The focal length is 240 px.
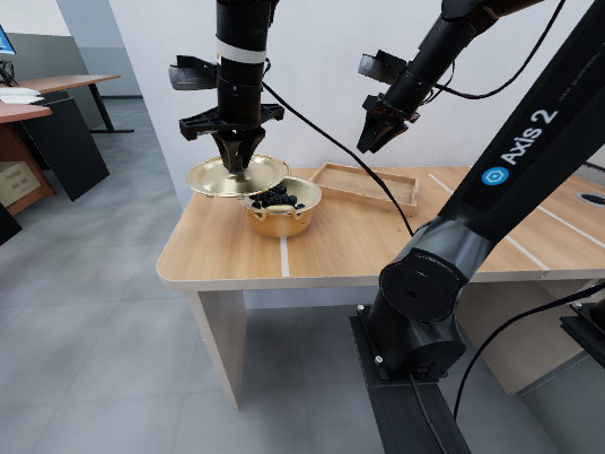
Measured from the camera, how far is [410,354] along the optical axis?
0.756 feet

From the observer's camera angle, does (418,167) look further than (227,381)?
Yes

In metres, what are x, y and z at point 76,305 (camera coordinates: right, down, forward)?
(-1.157, 0.404, 1.106)

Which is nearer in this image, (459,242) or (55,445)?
(459,242)

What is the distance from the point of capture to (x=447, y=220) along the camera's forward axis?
0.193 metres

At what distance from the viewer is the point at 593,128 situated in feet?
0.437

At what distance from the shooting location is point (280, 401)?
0.857m

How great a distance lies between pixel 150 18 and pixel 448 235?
705mm

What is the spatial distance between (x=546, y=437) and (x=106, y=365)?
1.636 m

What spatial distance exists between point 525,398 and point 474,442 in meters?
0.279

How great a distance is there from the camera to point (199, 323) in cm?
48.5

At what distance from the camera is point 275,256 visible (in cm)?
42.0

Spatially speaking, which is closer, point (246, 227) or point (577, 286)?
point (246, 227)

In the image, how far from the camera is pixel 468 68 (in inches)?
25.22

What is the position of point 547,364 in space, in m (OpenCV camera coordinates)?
(0.779, 0.446, 0.814)

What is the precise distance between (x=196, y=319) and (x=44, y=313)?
48.30 inches

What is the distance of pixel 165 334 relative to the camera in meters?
1.023
